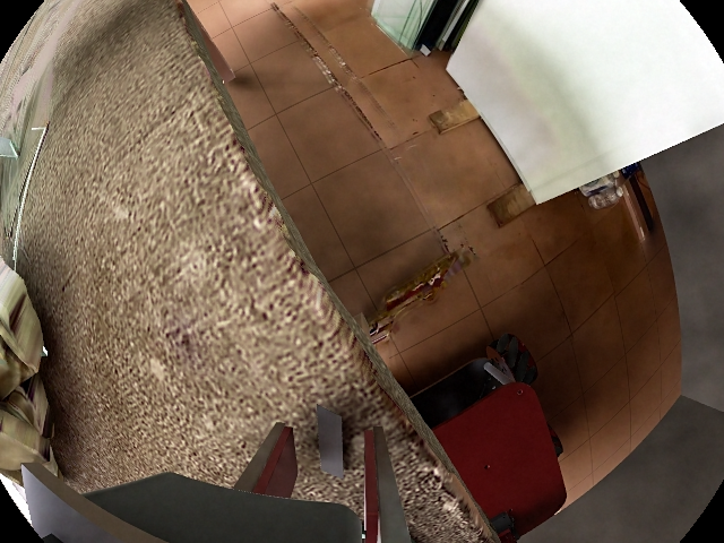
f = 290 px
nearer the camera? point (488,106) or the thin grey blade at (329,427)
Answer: The thin grey blade at (329,427).
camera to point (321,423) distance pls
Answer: Approximately 0.096 m.
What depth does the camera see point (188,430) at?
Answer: Approximately 0.099 m.
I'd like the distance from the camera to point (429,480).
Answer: Approximately 0.099 m.
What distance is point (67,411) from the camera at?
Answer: Approximately 0.098 m.
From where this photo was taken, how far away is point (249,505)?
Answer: Approximately 0.019 m.
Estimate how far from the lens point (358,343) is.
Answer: Approximately 0.103 m.
